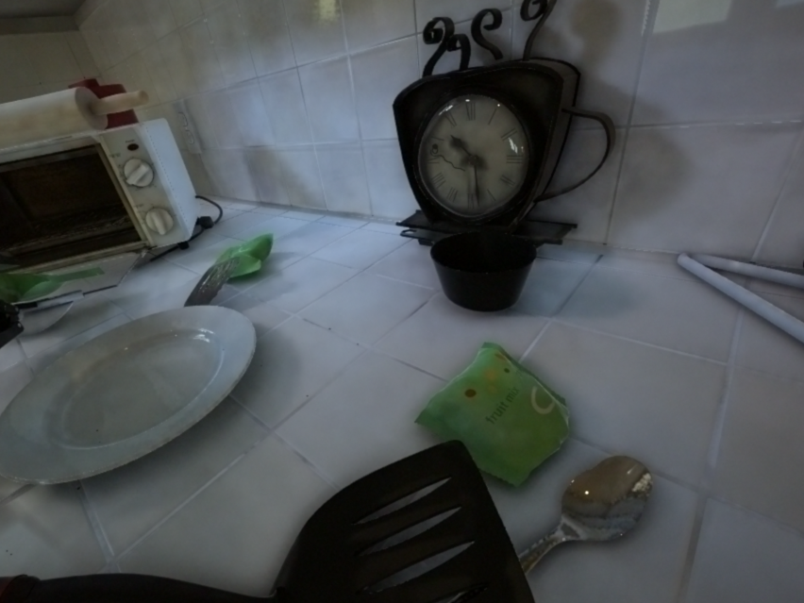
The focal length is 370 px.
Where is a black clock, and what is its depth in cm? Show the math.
Pixel: (490, 159)
Edges: (394, 120), (604, 113)
Span in pixels = sqrt((604 - 394)^2 + (120 - 113)^2) = 210 px
Physical span: about 20.9 cm
Distance from the camera = focal length * physical span / span in pixels = 370 * 20.9 / 210 = 36.8 cm
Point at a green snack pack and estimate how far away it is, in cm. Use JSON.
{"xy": [36, 283], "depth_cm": 43.7}
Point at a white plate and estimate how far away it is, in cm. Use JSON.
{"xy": [176, 355], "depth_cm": 36.0}
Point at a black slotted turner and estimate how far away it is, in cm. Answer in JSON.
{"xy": [320, 580], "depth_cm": 16.4}
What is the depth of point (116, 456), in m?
0.244
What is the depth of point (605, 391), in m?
0.247
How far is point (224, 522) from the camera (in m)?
0.217
